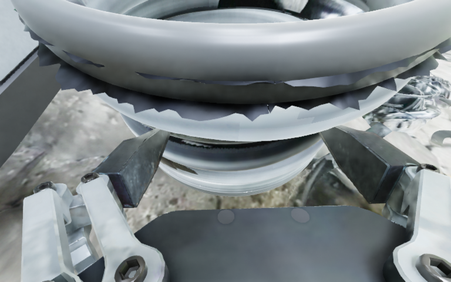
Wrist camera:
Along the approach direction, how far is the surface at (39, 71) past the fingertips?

94 mm.

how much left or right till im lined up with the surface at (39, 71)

Left: 230 mm.

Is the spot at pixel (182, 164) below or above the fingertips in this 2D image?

Below.

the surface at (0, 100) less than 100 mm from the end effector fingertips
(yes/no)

No.

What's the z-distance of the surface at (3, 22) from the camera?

184 mm.

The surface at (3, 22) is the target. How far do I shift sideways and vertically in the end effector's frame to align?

Left: 235 mm, up: 65 mm.

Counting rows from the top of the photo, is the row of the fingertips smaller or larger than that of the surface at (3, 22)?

Larger.

